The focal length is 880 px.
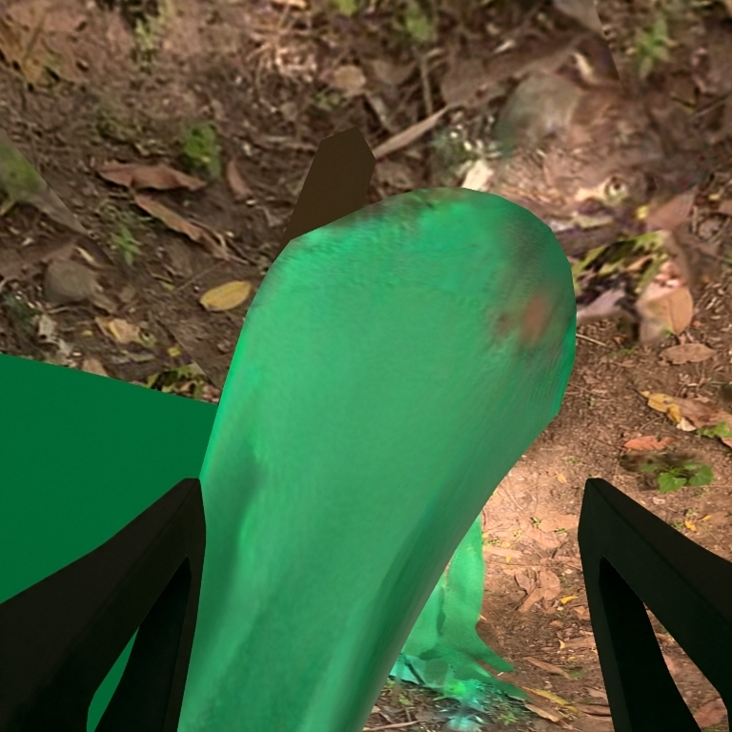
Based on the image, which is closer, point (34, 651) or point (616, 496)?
point (34, 651)

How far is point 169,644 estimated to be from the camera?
0.142 meters

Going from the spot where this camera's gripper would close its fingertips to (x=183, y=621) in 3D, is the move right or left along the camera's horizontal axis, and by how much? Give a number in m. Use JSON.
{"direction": "left", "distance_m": 0.035}

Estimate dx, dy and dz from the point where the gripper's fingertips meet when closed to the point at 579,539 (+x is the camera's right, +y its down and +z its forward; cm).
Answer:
(3.5, 0.6, 0.1)

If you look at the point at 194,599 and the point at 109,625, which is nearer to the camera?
the point at 109,625

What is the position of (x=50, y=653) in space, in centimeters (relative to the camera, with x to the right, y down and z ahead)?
(-3.4, 3.1, 9.4)

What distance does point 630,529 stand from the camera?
132 millimetres

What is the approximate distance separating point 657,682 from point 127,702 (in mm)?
83

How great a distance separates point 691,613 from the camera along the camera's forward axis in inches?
4.37

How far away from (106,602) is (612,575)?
85 millimetres

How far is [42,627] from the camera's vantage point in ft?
0.328

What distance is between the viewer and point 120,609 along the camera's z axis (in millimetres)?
112

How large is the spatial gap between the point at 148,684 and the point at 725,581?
0.087m

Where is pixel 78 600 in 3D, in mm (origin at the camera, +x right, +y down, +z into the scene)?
(-35, 29, 107)

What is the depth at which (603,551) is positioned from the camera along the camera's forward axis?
145 mm

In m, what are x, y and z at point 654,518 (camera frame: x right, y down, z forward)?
(0.044, 0.023, 0.135)

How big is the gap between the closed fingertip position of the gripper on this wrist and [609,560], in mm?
40

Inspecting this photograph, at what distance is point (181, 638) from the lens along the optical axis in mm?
144

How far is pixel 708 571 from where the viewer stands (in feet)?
0.379

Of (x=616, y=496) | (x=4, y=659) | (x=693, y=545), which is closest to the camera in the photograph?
(x=4, y=659)

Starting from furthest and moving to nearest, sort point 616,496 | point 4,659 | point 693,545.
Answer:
point 616,496 > point 693,545 > point 4,659

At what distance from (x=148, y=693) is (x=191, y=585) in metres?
0.019

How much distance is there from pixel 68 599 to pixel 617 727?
0.089 m

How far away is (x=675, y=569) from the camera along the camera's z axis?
116 millimetres

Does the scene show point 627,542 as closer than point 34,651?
No
